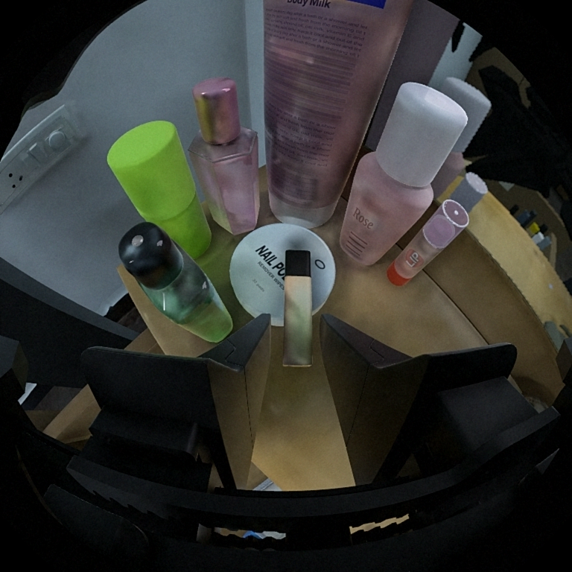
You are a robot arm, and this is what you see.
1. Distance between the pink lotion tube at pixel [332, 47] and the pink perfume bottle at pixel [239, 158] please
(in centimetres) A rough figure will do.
7 centimetres
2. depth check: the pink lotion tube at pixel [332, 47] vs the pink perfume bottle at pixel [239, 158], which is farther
the pink perfume bottle
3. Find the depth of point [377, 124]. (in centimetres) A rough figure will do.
12 centimetres
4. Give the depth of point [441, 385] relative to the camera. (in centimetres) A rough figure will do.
4 centimetres
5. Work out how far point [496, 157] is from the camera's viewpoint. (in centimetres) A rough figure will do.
7 centimetres
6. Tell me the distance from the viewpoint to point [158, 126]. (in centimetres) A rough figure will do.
9 centimetres
